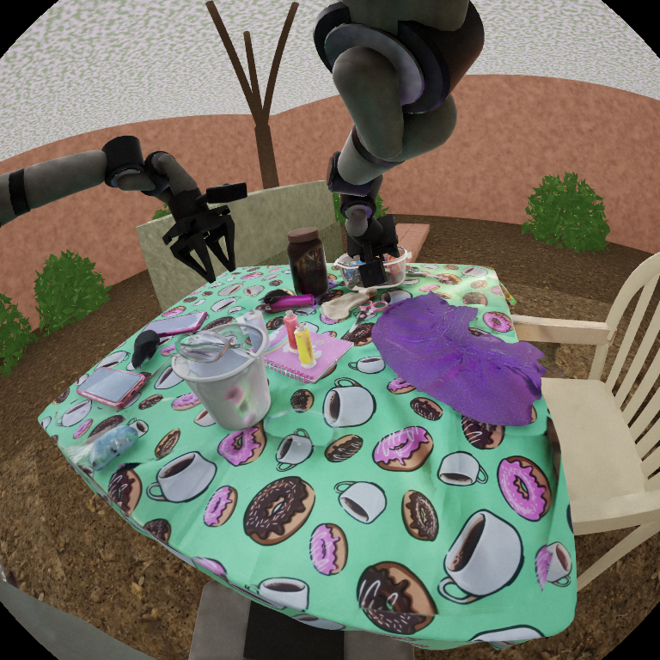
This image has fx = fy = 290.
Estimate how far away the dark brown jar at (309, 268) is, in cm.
59.6
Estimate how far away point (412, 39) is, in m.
0.085
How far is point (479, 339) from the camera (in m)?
0.413
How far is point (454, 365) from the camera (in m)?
0.372
